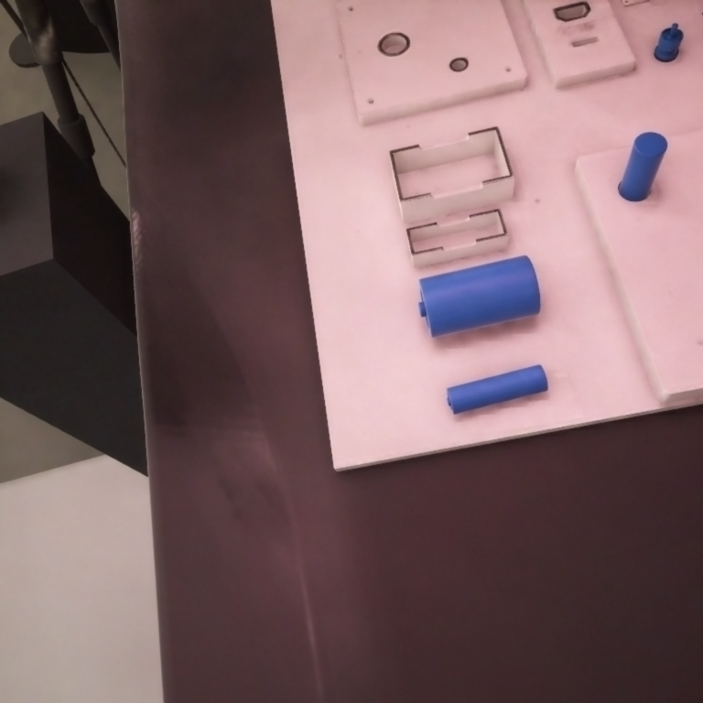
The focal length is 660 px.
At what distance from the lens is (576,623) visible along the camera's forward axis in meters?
0.302

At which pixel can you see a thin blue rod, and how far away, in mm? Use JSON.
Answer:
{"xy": [459, 396], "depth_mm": 333}

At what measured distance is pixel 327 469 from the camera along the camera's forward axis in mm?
350

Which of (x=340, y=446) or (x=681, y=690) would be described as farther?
(x=340, y=446)

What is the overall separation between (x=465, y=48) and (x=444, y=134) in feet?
0.216

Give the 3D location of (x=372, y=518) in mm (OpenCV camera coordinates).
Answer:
(10, 85, 336)

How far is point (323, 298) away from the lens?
386 millimetres

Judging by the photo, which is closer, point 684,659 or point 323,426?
point 684,659

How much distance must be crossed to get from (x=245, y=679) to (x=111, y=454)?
49.5 centimetres

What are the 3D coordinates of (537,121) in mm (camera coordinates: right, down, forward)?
(117, -144, 414)

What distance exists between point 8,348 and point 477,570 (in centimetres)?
40.1

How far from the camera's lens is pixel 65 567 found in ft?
2.922

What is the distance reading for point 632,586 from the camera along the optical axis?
0.304 meters

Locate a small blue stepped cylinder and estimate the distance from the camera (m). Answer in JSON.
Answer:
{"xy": [673, 38], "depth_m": 0.406}

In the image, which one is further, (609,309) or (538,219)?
(538,219)

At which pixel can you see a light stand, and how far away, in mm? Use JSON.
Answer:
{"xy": [48, 57], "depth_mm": 692}

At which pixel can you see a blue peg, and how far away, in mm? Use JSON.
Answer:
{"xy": [636, 168], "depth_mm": 343}

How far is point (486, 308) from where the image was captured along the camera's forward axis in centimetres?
33.8

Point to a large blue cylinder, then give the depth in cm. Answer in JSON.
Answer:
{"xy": [490, 286], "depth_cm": 33.6}

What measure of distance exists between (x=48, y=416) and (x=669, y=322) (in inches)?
21.59

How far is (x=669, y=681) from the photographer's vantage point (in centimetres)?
28.7

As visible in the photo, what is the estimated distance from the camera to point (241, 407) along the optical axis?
1.225ft
